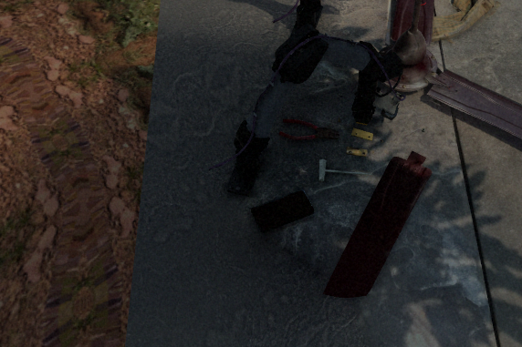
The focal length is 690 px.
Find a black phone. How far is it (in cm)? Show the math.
Location: (297, 205)
Opposite edges: (255, 221), (309, 201)
Size in the image = √((309 − 255)² + (221 − 201)²) = 58 px
Real size ≈ 16.5 cm
Depth = focal length × real size ÷ size in the image = 690 × 16.5 ÷ 58 = 196.3 cm
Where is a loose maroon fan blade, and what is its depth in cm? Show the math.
Location: (366, 242)
Opposite edges: (360, 218), (397, 237)
Size in the image = √((397 − 360)² + (237 − 218)²) = 42 px
Real size ≈ 11.9 cm
Depth = focal length × real size ÷ size in the image = 690 × 11.9 ÷ 42 = 195.5 cm
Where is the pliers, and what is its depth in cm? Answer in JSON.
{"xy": [331, 136], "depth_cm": 209.9}
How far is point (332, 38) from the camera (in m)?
1.771
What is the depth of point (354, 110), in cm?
203.2
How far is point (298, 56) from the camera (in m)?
1.742
